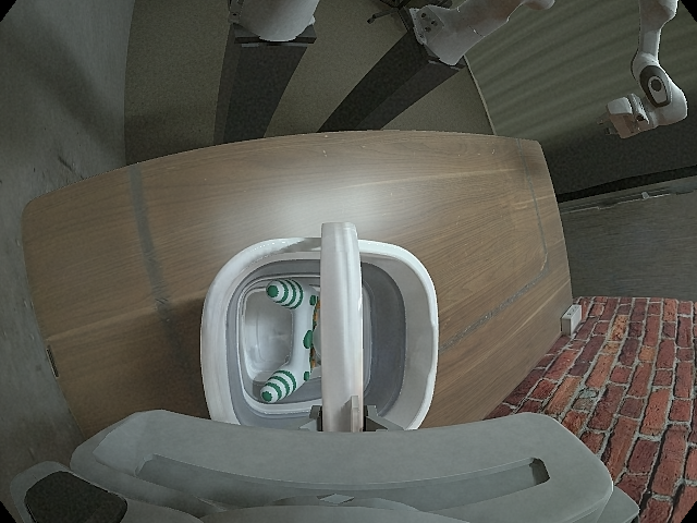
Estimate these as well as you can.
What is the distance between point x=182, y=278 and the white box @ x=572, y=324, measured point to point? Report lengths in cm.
118.4 cm
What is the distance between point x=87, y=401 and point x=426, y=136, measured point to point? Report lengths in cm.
82.3 cm
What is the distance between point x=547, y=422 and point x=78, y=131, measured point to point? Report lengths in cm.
99.1 cm
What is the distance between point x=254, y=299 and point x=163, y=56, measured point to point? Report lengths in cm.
156.5 cm
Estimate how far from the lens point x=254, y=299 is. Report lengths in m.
0.413 m
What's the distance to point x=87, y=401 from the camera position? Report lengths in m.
0.277 m
